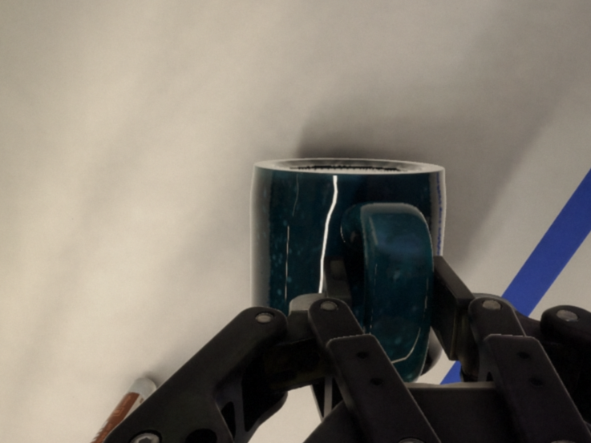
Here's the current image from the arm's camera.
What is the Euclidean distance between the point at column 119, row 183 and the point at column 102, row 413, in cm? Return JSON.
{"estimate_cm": 16.8}

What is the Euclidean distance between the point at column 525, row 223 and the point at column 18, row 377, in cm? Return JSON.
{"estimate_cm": 35.4}

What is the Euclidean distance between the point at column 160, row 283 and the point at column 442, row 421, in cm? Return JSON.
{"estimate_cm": 23.4}

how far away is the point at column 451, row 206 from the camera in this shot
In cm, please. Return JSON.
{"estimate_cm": 27.4}

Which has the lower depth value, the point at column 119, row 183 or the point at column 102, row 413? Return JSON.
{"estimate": "point at column 119, row 183"}

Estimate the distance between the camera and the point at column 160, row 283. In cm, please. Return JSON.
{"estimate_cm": 29.2}

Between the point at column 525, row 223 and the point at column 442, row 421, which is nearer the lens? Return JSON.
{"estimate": "point at column 442, row 421"}

